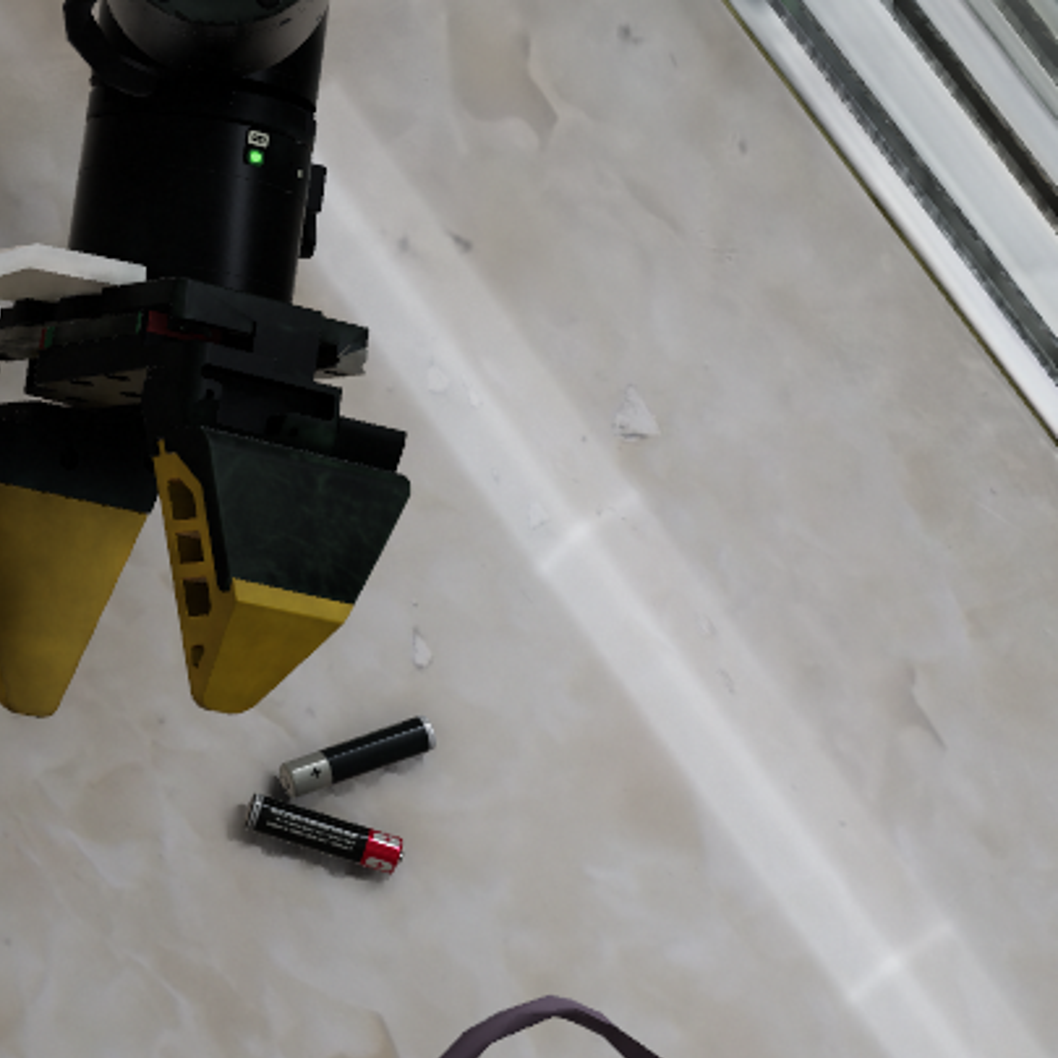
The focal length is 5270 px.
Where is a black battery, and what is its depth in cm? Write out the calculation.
Position in the image: (325, 837)
Endpoints: (247, 809), (401, 858)
Span in pixels = sqrt((401 - 247)**2 + (858 - 809)**2) = 162 px
Physical span ~ 4.3 cm
Depth = focal length * physical span / span in pixels = 5270 * 4.3 / 162 = 139.9 cm
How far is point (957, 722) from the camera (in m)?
1.45
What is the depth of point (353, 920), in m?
1.40
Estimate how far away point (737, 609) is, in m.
1.45
